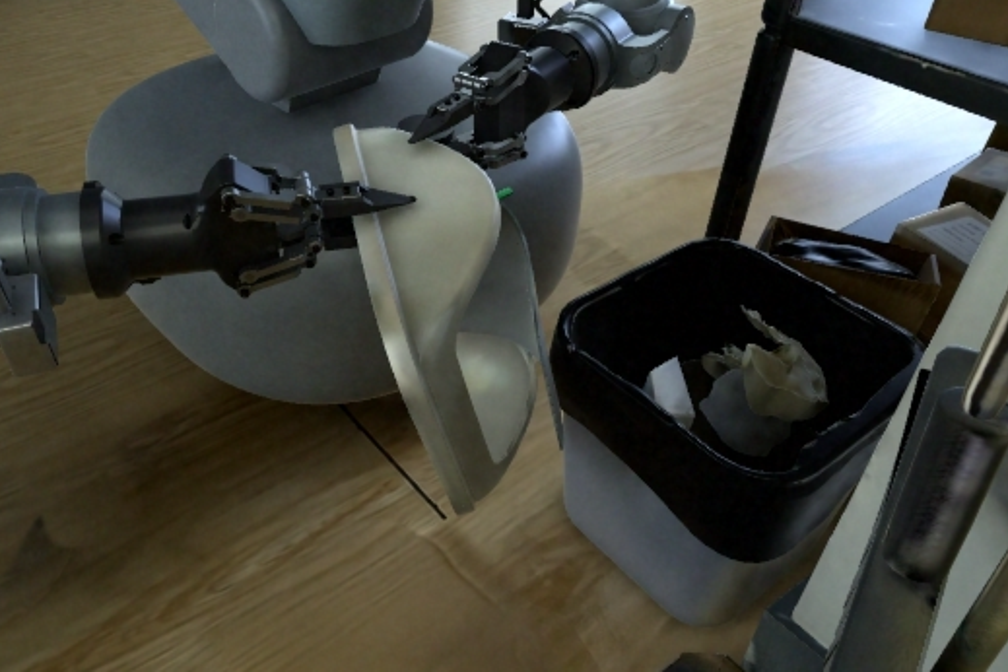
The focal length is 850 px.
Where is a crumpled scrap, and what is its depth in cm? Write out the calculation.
Location: (752, 424)
Endpoints: (709, 419), (800, 342)
Size in the image = √((800 - 709)² + (419 - 342)²) = 119 px
Physical size ≈ 10.3 cm
Depth = focal length × physical size / size in the image = 850 × 10.3 / 119 = 73.6 cm
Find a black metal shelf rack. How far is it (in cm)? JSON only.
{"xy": [995, 82], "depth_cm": 62.5}
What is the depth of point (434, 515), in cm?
86.0
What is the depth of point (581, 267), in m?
1.200
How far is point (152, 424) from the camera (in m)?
0.960
